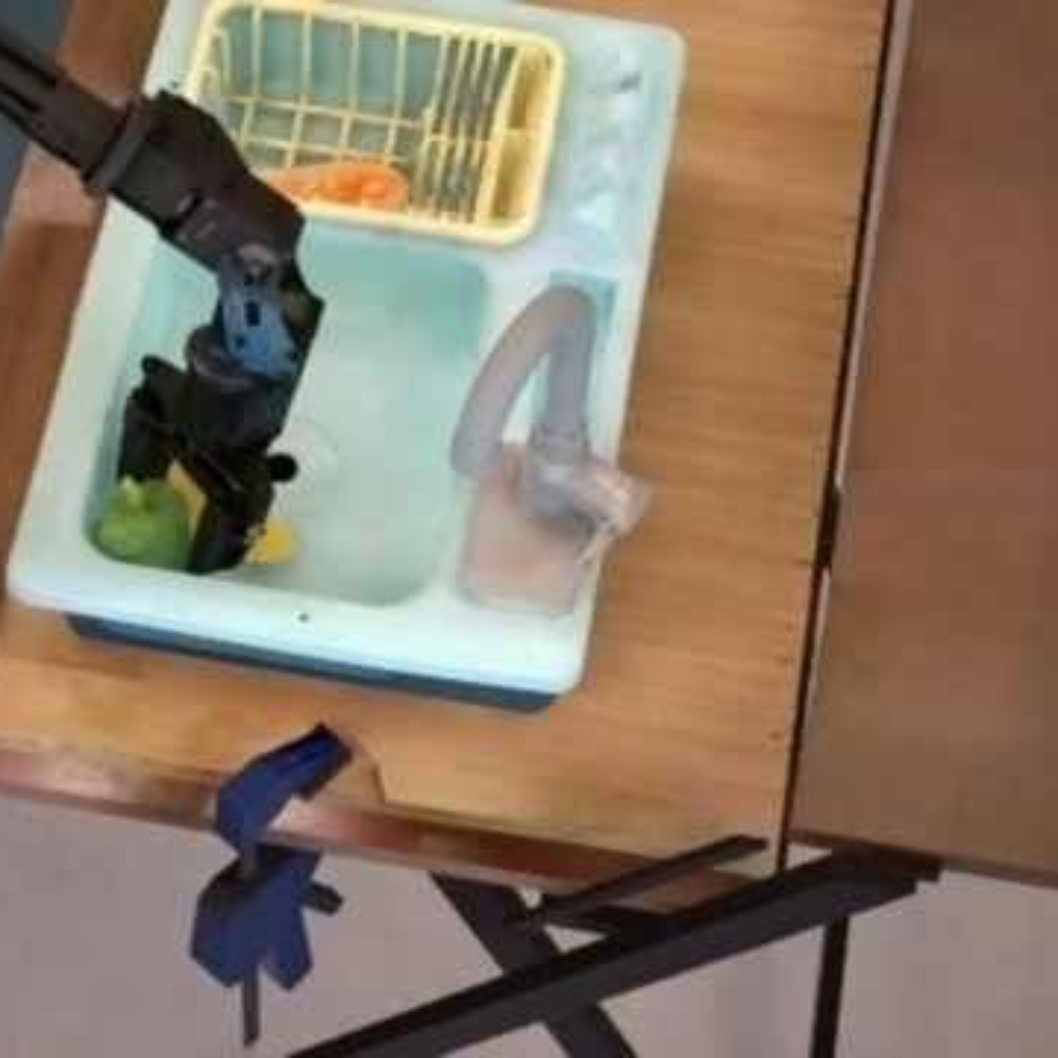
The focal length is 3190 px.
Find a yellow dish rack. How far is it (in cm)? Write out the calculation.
Pixel: (515, 145)
Edge pixels: (182, 88), (552, 144)
Span in pixels = √((552 − 182)² + (144 − 88)²) = 374 px
Physical span ≈ 18.6 cm
Distance = focal length × physical span ÷ span in pixels = 3190 × 18.6 ÷ 374 = 158.6 cm
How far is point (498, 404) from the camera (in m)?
1.294
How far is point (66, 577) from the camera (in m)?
1.443
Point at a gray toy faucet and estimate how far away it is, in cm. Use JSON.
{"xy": [571, 321], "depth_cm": 131.1}
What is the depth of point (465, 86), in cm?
164.5
